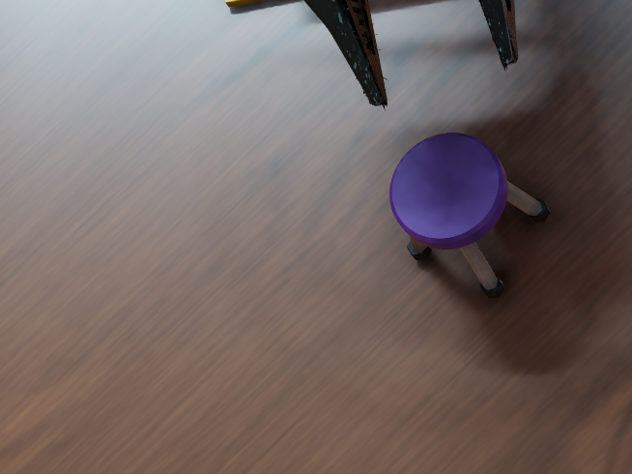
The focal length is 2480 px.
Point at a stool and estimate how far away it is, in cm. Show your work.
Position in the image: (424, 193)
Opposite edges: (437, 248), (494, 154)
Apparent size = √((494 − 437)² + (248 − 154)²) = 110 px
Actual size ≈ 4.3 cm
Depth = focal length × actual size / apparent size = 2480 × 4.3 / 110 = 96.9 cm
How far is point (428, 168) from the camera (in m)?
0.967
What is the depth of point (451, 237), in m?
0.953
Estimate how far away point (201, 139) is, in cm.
106.4
